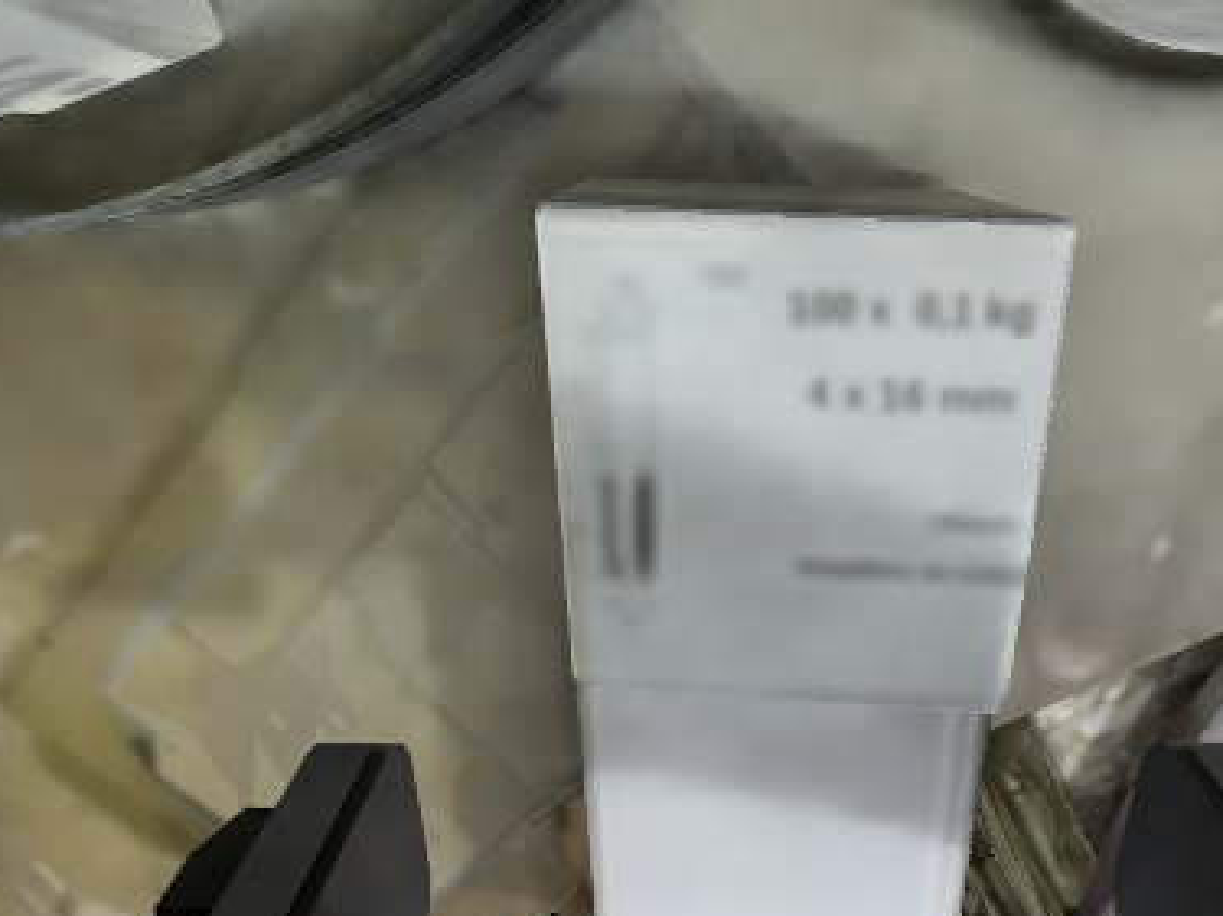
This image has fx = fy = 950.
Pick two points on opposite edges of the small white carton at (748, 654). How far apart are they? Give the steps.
True size ≈ 3.8 cm
Opposite edges: (571, 648), (1010, 664)
Size in pixels = √((1010 - 571)² + (664 - 648)²) = 439 px
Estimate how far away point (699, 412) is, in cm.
7.5
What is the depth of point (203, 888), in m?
0.070
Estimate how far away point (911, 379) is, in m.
0.073
